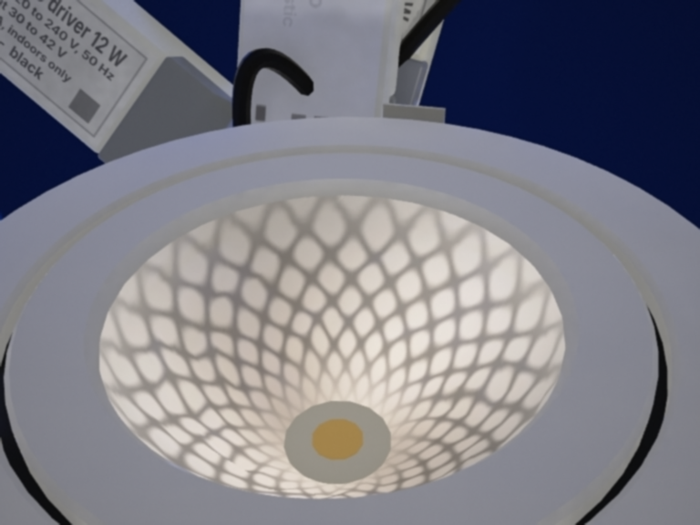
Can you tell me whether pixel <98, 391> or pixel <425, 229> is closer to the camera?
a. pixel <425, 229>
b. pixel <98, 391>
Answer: b.
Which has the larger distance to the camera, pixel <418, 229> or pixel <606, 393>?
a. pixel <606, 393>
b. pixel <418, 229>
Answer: b.
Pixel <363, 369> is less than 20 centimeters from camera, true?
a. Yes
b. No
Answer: a.
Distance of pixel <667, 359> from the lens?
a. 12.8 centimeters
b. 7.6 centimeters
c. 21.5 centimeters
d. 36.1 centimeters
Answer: b.
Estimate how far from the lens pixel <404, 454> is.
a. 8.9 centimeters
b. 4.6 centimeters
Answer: a.
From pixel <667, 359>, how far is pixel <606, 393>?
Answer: 1.0 centimeters
